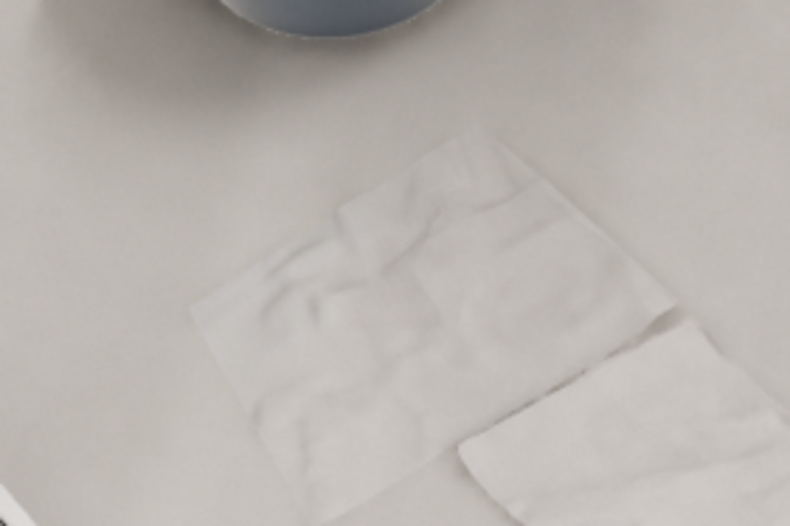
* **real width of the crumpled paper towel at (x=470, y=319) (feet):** 0.6
